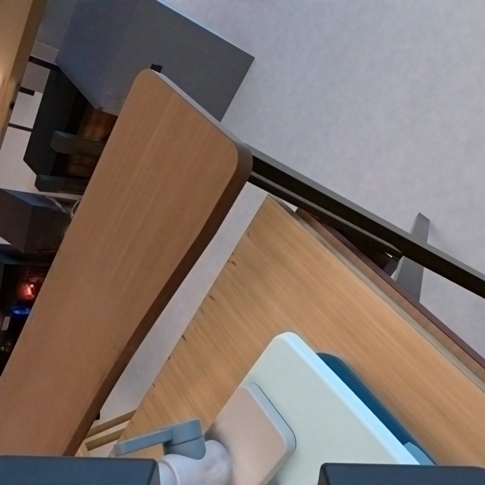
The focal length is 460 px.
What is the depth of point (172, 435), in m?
0.273
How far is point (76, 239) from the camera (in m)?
0.424
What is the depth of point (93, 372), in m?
0.389
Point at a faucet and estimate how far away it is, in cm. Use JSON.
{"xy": [258, 433], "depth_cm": 27.3}
